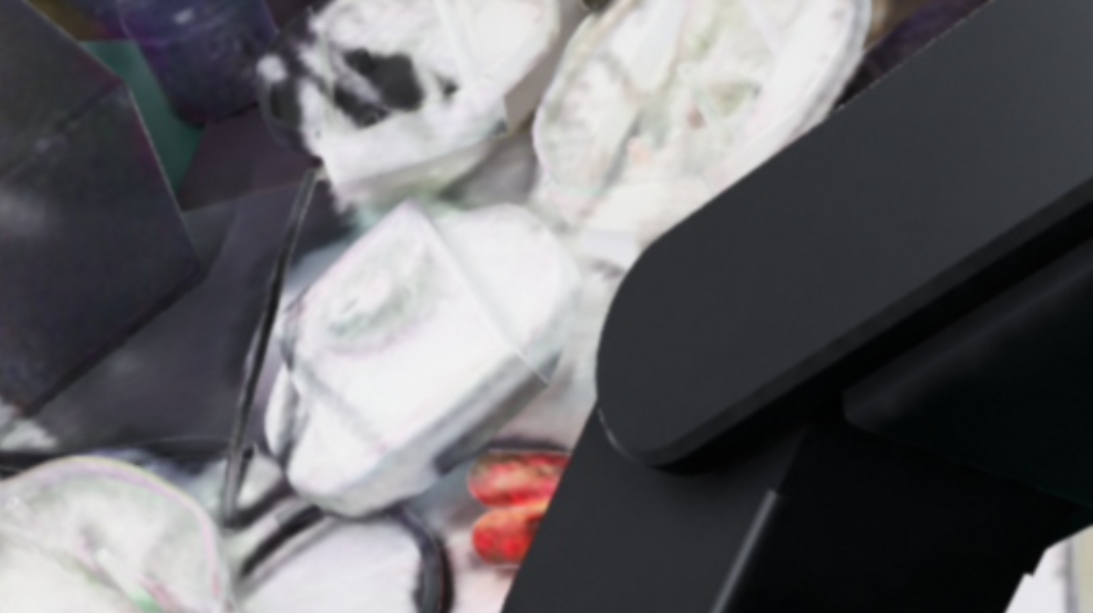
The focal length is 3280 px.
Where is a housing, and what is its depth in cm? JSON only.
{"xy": [394, 347], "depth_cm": 93.5}
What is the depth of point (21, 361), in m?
1.05
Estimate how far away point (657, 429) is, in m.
0.54
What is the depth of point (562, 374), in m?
0.96
